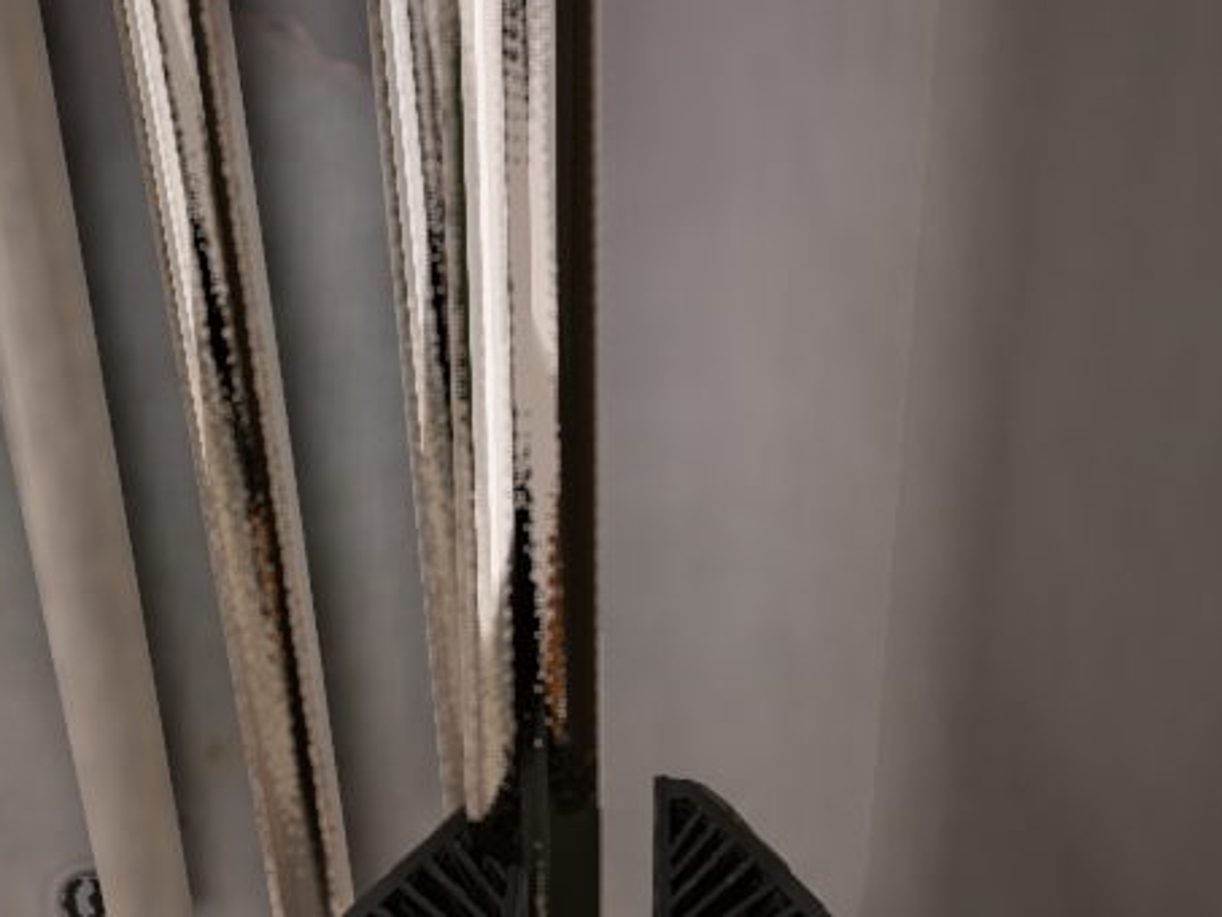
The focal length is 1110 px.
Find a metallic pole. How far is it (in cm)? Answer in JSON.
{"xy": [551, 311], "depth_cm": 10.7}
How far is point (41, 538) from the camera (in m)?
0.188
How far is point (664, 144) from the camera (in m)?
0.177
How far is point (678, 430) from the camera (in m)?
0.194
